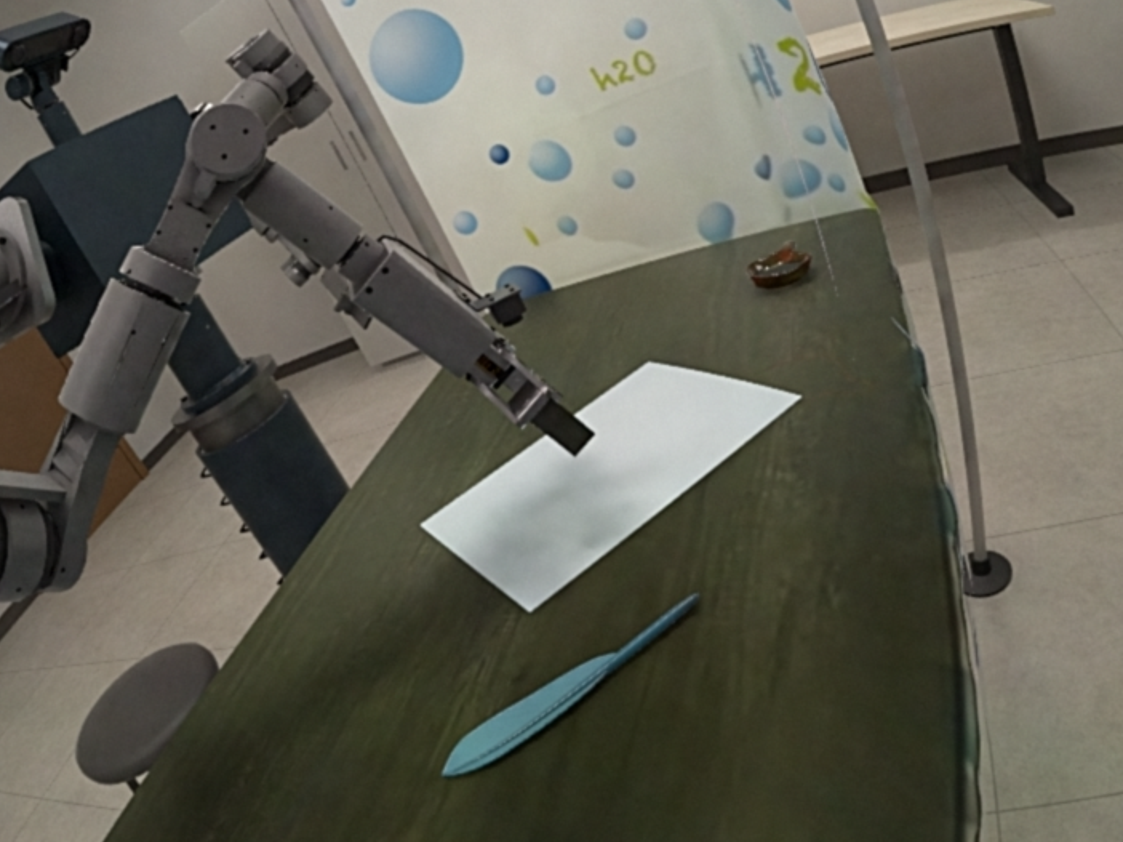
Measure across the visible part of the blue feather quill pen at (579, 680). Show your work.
True size ≈ 18.9 cm
Endpoints: (441, 773), (692, 606)
Apparent size = √((692 - 441)² + (773 - 606)²) = 301 px
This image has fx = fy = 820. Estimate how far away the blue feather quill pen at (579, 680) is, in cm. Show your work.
Depth = focal length · true size / apparent size = 820 · 18.9 / 301 = 51.5 cm
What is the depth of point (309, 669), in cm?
65.6
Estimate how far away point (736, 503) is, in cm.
57.5
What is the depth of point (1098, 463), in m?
1.331
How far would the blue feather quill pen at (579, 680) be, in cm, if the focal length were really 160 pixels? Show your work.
Depth = focal length · true size / apparent size = 160 · 18.9 / 301 = 10.0 cm
